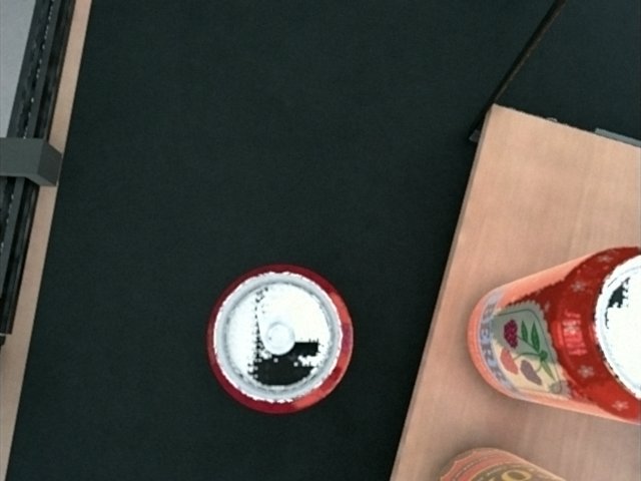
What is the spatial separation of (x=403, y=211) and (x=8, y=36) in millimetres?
1475

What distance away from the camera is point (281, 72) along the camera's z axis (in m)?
0.363

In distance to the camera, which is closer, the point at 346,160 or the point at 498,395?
the point at 498,395

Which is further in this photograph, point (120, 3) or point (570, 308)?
point (120, 3)

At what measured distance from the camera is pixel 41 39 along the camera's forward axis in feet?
1.164

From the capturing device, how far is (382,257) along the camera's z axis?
33.0 cm

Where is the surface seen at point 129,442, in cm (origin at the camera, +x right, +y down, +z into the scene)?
(-12.2, 13.0, 29.8)

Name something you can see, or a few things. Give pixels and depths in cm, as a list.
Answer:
- red cola can (267, 313): 20.1 cm

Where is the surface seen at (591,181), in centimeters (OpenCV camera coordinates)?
(17.6, -3.8, 30.1)

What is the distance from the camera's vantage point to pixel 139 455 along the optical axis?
0.296 m

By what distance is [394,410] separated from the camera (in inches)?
12.03

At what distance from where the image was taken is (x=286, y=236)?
0.332 meters

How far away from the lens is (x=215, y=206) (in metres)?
0.336

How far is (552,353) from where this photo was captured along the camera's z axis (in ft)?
0.574

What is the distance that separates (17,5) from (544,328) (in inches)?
65.91

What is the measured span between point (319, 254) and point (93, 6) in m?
0.273

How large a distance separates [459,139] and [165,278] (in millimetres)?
239

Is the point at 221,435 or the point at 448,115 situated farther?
the point at 448,115
